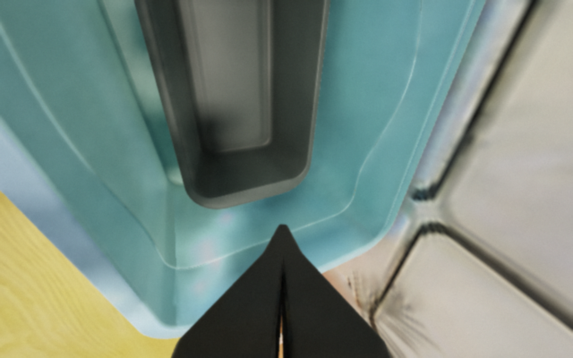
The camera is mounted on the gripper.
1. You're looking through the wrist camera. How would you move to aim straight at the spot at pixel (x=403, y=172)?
97 mm to the right, 8 mm up
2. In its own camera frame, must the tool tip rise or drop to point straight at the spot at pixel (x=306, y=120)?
up
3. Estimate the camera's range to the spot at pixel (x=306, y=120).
about 205 mm
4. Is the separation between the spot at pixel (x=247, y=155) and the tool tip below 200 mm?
yes
